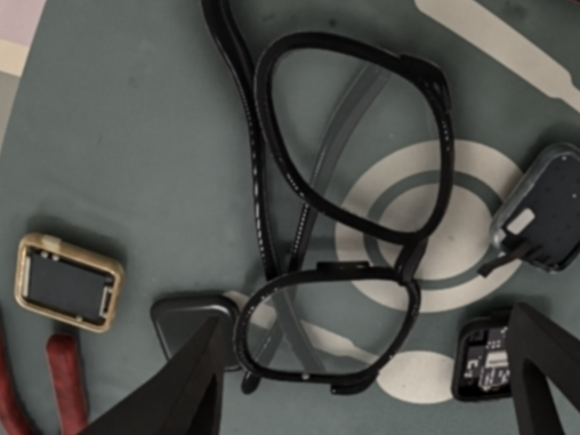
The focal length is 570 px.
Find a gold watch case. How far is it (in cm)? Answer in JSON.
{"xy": [47, 288], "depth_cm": 20.2}
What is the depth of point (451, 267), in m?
0.207
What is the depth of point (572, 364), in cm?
10.7
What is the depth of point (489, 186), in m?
0.187
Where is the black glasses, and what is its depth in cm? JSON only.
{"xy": [352, 99], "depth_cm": 16.1}
